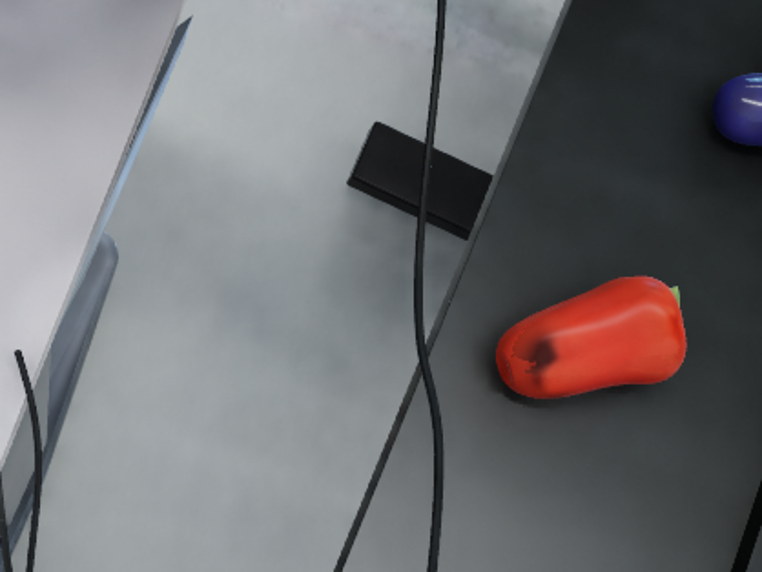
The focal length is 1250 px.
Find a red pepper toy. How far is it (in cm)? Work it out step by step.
Location: (648, 336)
Edge pixels: (496, 352), (683, 323)
Size in pixels = sqrt((683 - 496)^2 + (352 - 323)^2) = 189 px
True size: about 7.5 cm
Distance = focal length * true size / size in pixels = 1250 * 7.5 / 189 = 49.6 cm
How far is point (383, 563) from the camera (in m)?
0.536
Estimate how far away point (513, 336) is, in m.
0.524
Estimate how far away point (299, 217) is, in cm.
129.7
